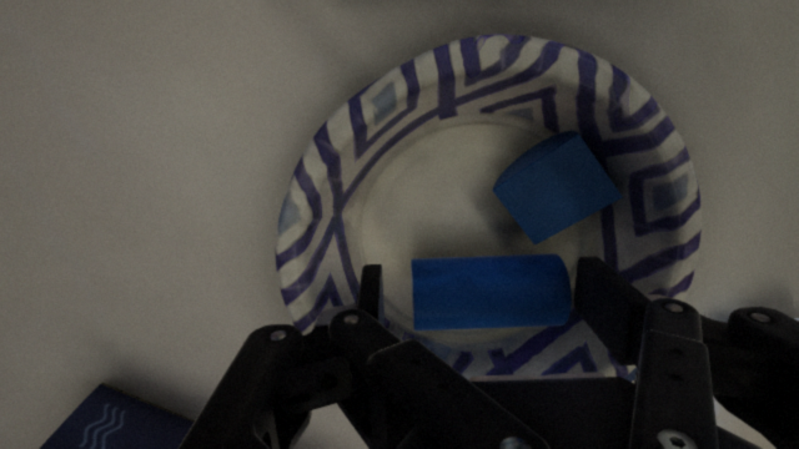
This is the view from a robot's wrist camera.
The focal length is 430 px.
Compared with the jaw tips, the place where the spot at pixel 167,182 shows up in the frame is higher.
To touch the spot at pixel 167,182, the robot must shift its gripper 12.7 centimeters to the left, 3.1 centimeters up and 2.4 centimeters forward.
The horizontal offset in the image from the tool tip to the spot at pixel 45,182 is 17.8 centimeters to the left.
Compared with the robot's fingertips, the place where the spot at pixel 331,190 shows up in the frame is higher.
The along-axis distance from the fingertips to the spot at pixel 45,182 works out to 2.4 centimeters.
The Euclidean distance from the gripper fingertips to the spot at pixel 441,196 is 3.5 centimeters.
